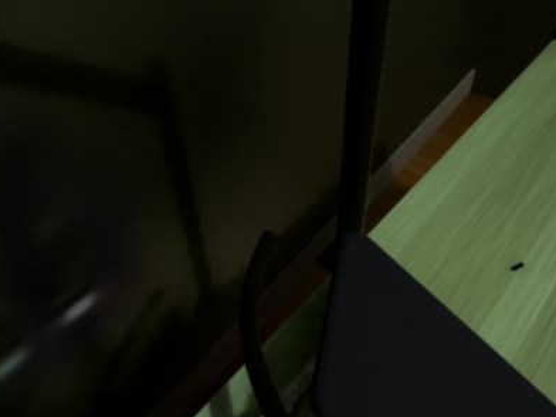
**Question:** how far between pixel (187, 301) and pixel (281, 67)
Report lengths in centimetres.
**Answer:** 51.8 cm

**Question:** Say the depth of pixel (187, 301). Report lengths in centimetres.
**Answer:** 101.6 cm

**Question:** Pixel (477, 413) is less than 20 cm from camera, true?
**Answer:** No

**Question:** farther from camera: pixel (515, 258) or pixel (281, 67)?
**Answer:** Pixel (281, 67)

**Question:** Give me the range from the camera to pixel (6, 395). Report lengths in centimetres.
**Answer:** 70.8 cm

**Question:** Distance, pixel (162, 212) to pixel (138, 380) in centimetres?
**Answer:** 39.2 cm

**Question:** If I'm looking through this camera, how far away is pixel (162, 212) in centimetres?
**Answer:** 83.0 cm

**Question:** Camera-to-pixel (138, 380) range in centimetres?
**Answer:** 98.5 cm

